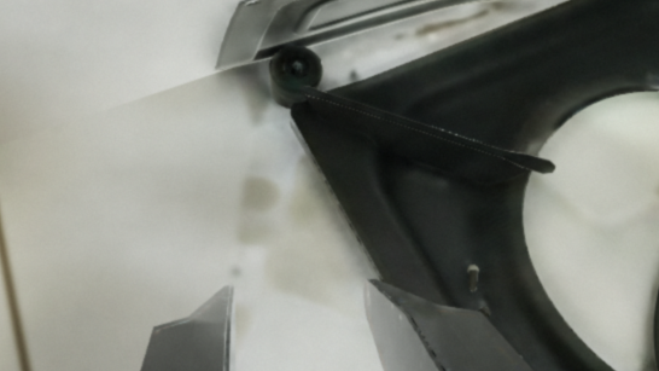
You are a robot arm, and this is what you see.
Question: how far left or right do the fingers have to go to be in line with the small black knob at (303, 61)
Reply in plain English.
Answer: Just about 12 millimetres right.

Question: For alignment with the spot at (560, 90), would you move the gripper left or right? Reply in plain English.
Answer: Looks like right.

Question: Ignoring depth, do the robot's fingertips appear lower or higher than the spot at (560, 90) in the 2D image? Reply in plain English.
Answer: The robot's fingertips are lower in the 2D image.

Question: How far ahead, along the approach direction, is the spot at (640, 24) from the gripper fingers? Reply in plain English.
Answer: 146 millimetres.

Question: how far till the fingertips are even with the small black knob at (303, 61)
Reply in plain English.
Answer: Around 118 millimetres forward.

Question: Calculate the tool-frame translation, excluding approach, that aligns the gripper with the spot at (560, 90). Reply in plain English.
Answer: It's 116 millimetres right and 33 millimetres up in the gripper's frame.

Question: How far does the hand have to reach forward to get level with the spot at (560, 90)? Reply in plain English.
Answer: Approx. 128 millimetres.

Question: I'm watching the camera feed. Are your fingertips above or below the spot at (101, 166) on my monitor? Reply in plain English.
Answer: The fingertips appear below the spot at (101, 166) in the picture.

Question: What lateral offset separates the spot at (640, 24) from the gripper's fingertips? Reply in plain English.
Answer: 156 millimetres right, approximately.

